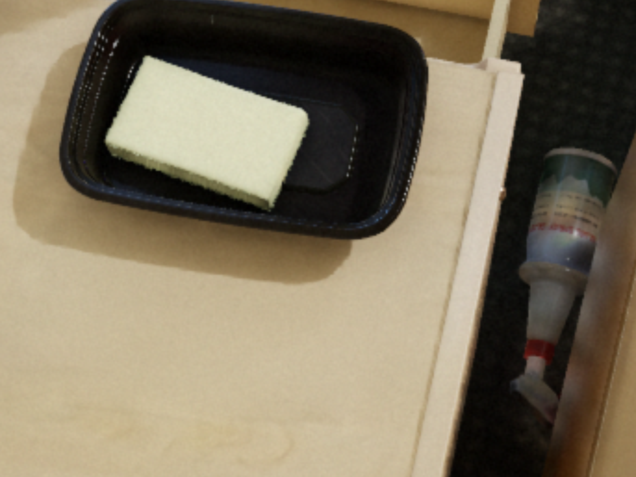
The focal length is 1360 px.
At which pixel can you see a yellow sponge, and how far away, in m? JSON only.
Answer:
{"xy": [214, 151], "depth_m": 0.862}

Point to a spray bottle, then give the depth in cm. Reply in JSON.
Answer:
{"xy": [577, 199], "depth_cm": 156.1}

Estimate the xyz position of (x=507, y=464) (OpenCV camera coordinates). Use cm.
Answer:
(21.0, 25.0, 153.6)

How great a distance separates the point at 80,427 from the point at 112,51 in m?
0.24

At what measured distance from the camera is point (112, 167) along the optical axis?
88.9 centimetres

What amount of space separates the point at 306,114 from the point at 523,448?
0.76 m

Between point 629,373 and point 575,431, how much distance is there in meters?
0.20

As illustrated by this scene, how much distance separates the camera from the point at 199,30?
89.7cm

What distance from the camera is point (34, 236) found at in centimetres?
87.6

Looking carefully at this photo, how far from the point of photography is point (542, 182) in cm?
159.6

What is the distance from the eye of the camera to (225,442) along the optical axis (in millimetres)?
822

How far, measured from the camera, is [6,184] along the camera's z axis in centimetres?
89.1

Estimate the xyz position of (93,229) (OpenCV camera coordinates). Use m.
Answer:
(-0.144, -0.006, 0.876)

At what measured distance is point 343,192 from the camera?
0.87 meters

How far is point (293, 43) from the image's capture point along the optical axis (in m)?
0.89
